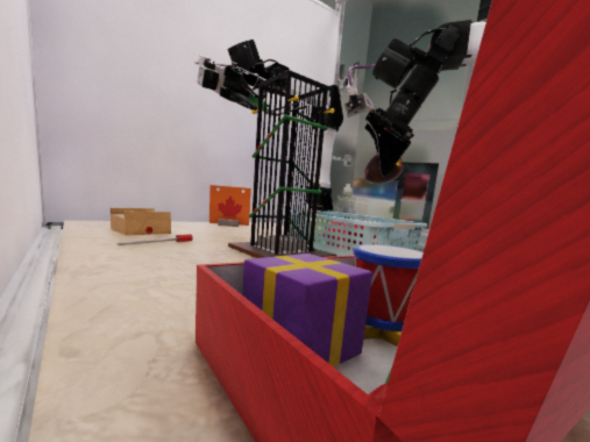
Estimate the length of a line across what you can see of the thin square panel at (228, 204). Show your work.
Real span ≈ 13.9 cm
Edge pixels: (209, 204), (250, 206)
Apparent span = √((250 − 209)² + (206 − 204)²) = 41 px
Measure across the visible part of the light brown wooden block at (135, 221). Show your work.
Real span ≈ 14.5 cm
Edge pixels: (110, 221), (171, 221)
Apparent span = 171 − 110 = 61 px
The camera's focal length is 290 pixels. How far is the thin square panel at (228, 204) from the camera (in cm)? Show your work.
Distance from the camera = focal length × real span ÷ apparent span = 290 × 13.9 ÷ 41 = 98.3 cm
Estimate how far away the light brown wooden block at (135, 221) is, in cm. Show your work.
Distance from the camera = focal length × real span ÷ apparent span = 290 × 14.5 ÷ 61 = 68.9 cm
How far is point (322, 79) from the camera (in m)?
1.320
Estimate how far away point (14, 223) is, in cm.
43.3
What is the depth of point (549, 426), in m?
0.061
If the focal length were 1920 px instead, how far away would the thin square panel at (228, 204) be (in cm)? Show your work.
Distance from the camera = focal length × real span ÷ apparent span = 1920 × 13.9 ÷ 41 = 650.9 cm
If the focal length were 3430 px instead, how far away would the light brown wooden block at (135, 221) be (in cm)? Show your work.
Distance from the camera = focal length × real span ÷ apparent span = 3430 × 14.5 ÷ 61 = 815.3 cm
